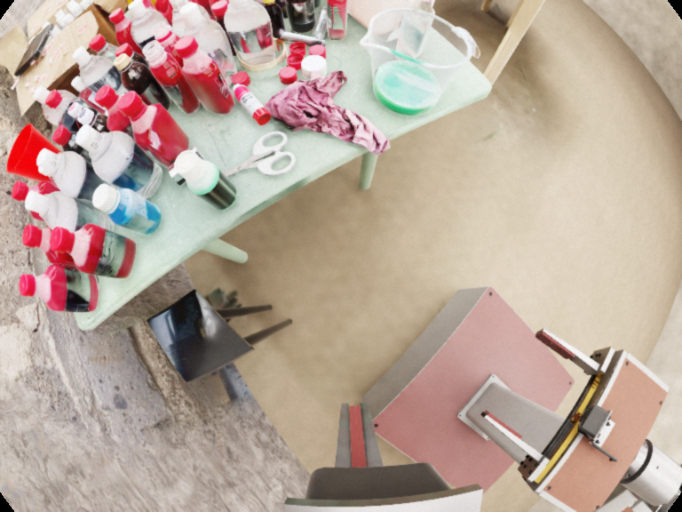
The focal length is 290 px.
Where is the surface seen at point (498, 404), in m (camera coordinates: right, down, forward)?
(0.444, 0.417, 0.646)

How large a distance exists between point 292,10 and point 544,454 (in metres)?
0.72

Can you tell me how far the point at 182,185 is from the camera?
39.8 centimetres

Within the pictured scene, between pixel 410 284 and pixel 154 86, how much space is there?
3.431 feet

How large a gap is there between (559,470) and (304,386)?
3.375 ft

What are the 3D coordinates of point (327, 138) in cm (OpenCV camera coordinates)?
(-2.1, -17.8, 40.8)

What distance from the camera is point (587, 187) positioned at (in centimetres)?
118.6

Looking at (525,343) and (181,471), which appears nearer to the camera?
(181,471)

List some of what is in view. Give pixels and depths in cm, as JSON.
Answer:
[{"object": "pink rag", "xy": [287, 104], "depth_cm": 37.6}, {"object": "red bottle", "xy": [164, 134], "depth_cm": 32.9}, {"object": "black stool", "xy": [207, 334], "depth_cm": 47.7}]

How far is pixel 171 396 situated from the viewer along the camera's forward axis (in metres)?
0.59

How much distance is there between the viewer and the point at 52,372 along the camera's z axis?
0.28 metres

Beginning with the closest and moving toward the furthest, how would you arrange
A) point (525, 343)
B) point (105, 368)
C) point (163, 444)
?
point (105, 368), point (163, 444), point (525, 343)

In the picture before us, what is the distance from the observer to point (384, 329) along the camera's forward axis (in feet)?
3.57

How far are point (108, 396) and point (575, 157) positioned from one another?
2.20 metres

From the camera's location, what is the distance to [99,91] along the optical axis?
0.842 feet

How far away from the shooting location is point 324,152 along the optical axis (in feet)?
1.33

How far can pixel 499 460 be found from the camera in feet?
2.37

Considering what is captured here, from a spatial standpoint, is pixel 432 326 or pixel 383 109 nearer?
pixel 383 109
